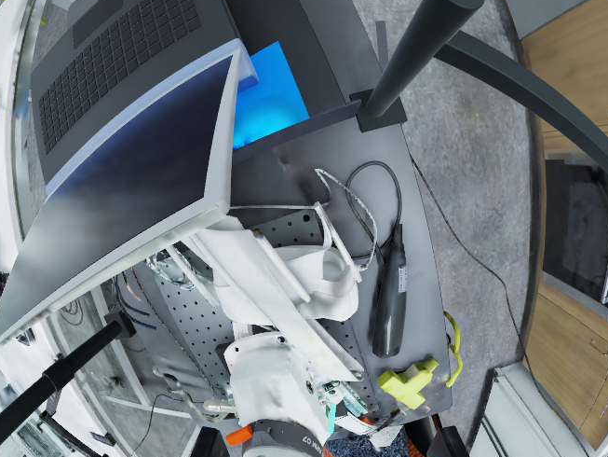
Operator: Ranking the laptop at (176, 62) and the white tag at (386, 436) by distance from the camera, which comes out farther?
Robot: white tag
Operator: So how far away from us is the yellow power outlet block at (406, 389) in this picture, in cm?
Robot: 41.3
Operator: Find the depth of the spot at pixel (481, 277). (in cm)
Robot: 113.1
